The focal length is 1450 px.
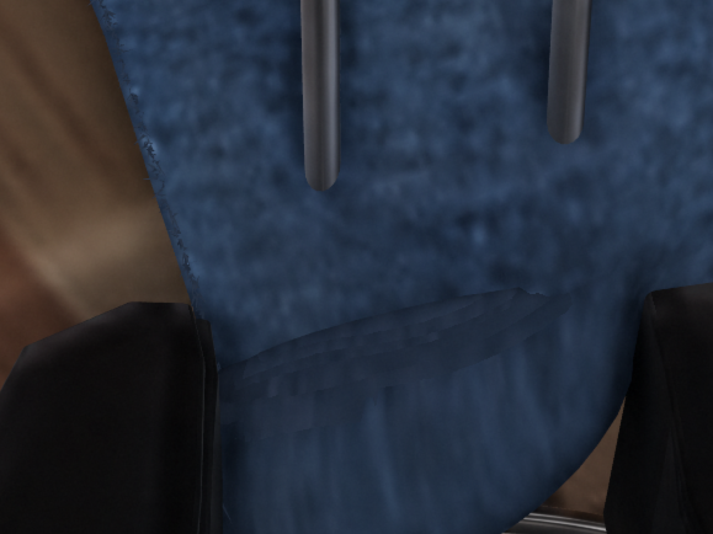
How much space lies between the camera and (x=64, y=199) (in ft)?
0.436

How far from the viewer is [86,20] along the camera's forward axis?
121 mm

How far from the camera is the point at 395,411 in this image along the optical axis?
0.091 meters

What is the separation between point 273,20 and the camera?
3.92 inches

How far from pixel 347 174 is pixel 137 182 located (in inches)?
1.50

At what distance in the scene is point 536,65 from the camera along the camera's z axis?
0.097 meters

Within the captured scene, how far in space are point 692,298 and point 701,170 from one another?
0.035 feet

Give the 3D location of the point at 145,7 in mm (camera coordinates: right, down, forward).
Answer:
(-15, -18, 100)

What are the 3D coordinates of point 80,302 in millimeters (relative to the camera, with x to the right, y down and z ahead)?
(-27, 3, 141)

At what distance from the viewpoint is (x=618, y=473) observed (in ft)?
0.329

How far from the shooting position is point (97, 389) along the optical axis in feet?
0.278

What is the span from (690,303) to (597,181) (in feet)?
0.035

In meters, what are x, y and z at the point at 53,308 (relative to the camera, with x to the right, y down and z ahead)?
(-0.030, 0.004, 0.141)

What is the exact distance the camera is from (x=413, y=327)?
96 millimetres

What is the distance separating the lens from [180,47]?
0.330ft

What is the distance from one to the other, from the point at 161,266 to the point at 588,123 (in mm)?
54
